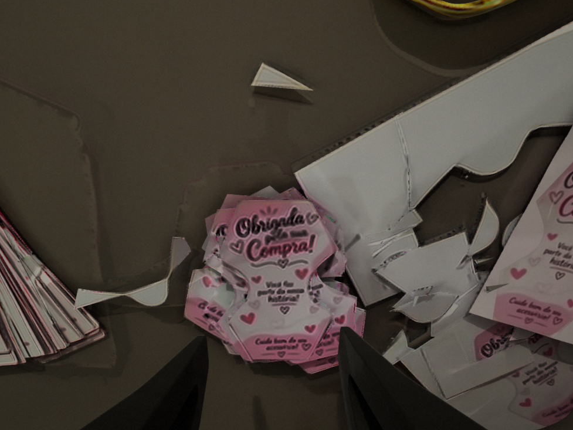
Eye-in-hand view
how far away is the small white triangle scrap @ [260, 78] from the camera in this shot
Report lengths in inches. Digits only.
4.8
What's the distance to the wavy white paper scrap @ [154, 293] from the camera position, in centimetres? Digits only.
14.2
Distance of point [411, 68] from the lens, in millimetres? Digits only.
124
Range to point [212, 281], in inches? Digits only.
5.7
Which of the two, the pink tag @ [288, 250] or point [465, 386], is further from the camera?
point [465, 386]
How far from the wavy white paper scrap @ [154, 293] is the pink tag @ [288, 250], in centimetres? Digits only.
6.6
